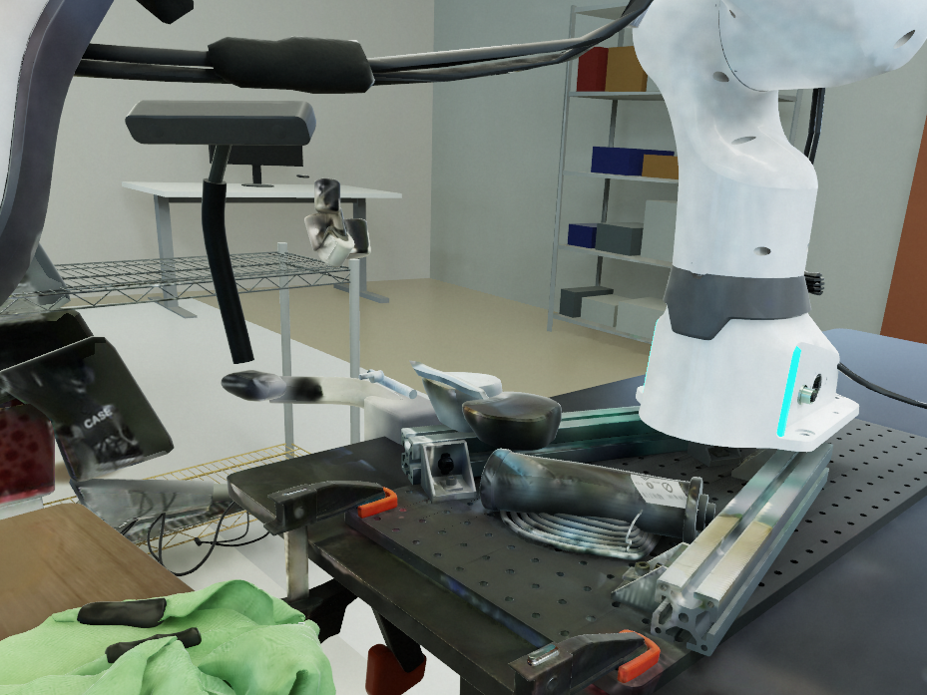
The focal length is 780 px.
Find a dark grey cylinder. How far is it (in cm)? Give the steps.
Location: (612, 503)
Edges: (480, 492), (705, 525)
Apparent size = sqrt((705 - 480)**2 + (525 - 492)**2) = 227 px
True size ~ 17.5 cm
Depth = focal length * true size / apparent size = 780 * 17.5 / 227 = 60.1 cm
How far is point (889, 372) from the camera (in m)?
1.194
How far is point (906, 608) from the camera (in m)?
0.553
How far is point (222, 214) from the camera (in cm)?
81.3
